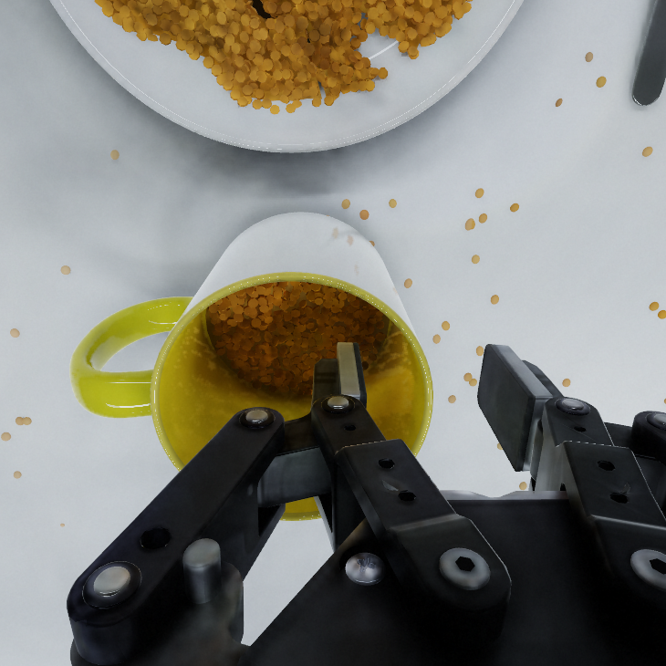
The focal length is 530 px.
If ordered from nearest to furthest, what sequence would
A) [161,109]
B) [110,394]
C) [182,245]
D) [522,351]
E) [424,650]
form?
[424,650]
[110,394]
[161,109]
[182,245]
[522,351]

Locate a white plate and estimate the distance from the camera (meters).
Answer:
(416, 87), 0.196 meters

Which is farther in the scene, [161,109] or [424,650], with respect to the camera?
[161,109]

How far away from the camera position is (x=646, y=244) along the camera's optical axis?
0.779 feet

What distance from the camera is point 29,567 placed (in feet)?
0.976

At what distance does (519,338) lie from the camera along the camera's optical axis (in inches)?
9.95

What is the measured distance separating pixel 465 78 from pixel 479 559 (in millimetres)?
196

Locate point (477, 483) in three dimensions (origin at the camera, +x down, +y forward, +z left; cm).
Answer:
(8.1, 28.4, -7.7)

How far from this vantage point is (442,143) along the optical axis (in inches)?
8.64

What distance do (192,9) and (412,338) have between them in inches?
5.71

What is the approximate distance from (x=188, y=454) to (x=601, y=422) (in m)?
0.117

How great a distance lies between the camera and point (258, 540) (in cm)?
11.0

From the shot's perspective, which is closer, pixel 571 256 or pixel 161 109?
pixel 161 109

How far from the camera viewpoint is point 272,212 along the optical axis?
22.8cm

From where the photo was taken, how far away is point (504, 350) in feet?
0.515

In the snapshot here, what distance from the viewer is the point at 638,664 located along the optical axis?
66 millimetres

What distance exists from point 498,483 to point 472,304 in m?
0.104

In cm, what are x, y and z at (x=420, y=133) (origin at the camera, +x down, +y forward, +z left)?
(-8.2, 21.8, -3.6)
